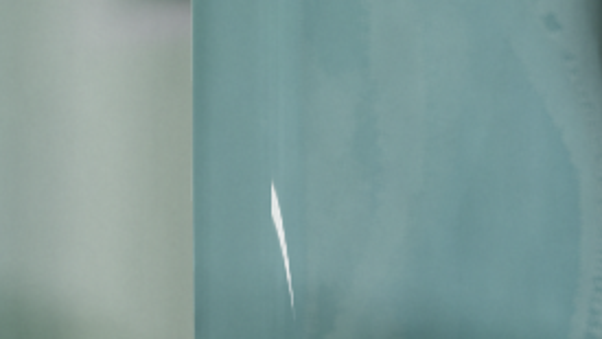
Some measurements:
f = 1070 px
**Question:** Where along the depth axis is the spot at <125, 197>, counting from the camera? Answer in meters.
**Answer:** 0.16

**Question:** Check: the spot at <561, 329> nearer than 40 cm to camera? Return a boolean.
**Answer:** True

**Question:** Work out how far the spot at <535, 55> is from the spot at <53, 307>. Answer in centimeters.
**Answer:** 8

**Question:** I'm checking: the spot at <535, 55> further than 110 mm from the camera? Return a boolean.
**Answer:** True

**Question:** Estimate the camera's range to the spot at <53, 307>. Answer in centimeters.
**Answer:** 14

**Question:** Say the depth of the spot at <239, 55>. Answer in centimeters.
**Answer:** 12

